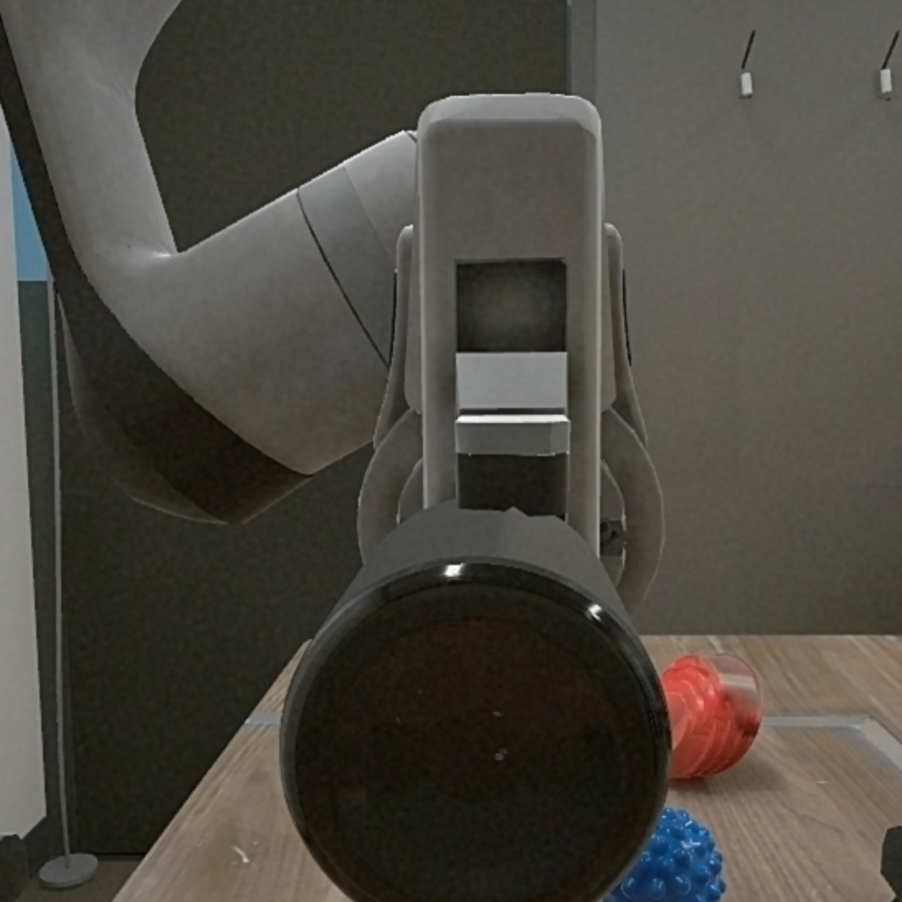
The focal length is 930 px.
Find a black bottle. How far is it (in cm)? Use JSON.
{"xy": [522, 785], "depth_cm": 10.8}
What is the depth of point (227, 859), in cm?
50.5
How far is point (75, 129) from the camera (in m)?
0.340
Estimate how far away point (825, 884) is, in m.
0.477
